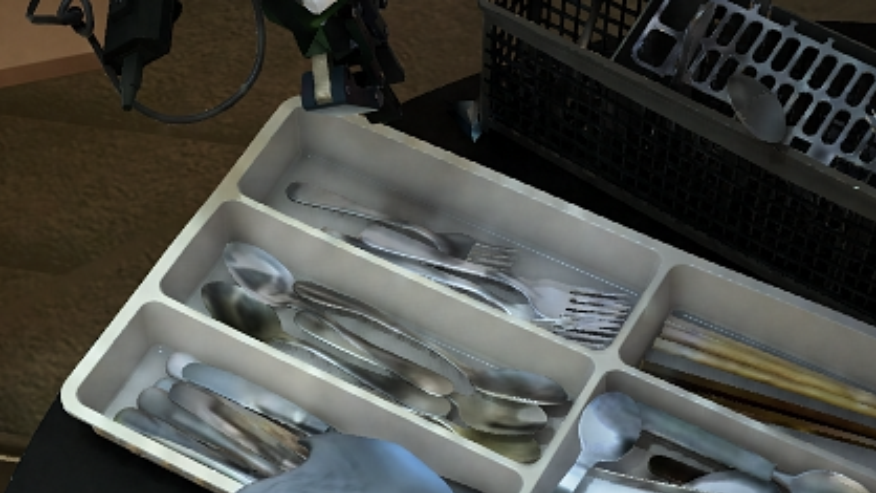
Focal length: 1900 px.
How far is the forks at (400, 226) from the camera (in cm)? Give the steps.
Real size: about 15.4 cm
Opposite edges: (285, 190), (501, 258)
Size in pixels = sqrt((501 - 285)^2 + (258 - 190)^2) = 226 px
Distance from the camera = focal length * real size / size in pixels = 1900 * 15.4 / 226 = 129.5 cm
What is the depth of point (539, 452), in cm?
114.8
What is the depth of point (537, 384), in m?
1.180
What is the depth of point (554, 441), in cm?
111.7
